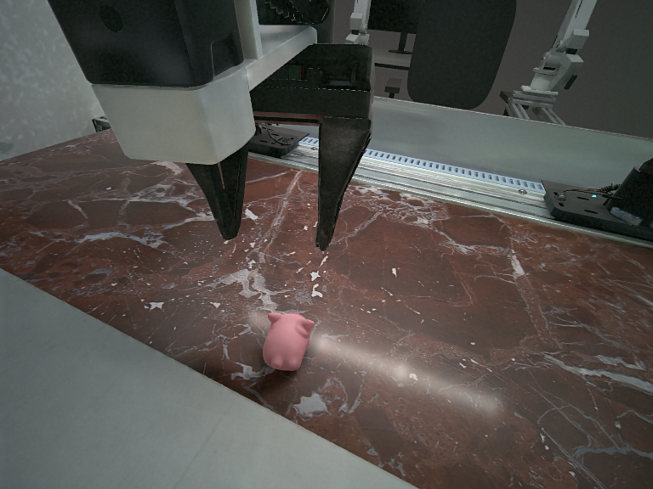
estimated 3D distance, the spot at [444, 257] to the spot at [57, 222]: 435 millimetres
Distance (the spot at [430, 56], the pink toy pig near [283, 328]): 1873 millimetres
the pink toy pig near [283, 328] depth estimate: 216 millimetres
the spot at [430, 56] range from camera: 1627 millimetres
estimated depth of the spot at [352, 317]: 261 millimetres
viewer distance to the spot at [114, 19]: 63 millimetres
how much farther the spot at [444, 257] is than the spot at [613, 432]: 134 millimetres
